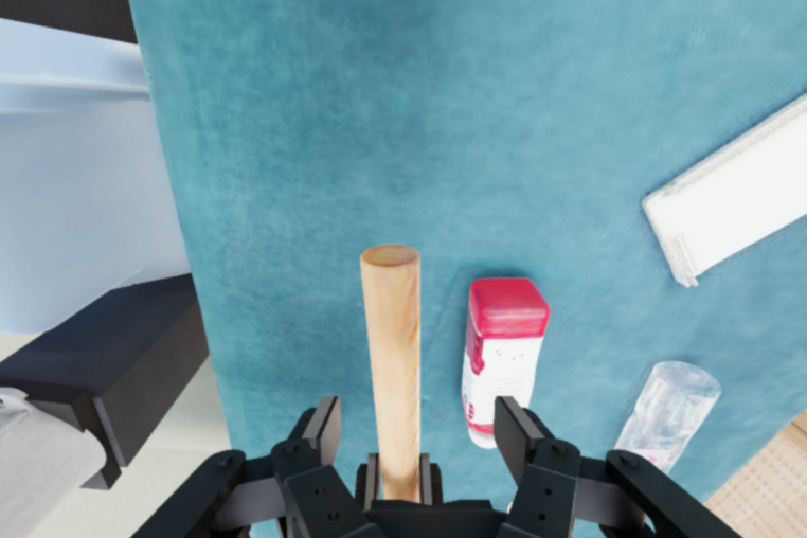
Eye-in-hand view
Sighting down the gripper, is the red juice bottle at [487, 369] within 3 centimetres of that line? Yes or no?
no
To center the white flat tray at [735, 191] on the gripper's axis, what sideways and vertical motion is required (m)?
right: 0.261 metres; up: 0.120 metres
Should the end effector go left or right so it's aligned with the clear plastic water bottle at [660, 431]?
right
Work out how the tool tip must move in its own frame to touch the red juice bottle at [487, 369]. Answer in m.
right: 0.070 metres; down: 0.030 metres; forward: 0.142 metres
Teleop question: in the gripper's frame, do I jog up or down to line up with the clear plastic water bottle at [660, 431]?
down
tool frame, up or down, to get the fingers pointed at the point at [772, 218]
up
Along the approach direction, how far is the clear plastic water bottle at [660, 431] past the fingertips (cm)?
19.0 centimetres
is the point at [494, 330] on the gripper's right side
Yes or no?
yes
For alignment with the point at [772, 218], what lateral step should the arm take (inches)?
right: 12.0 inches
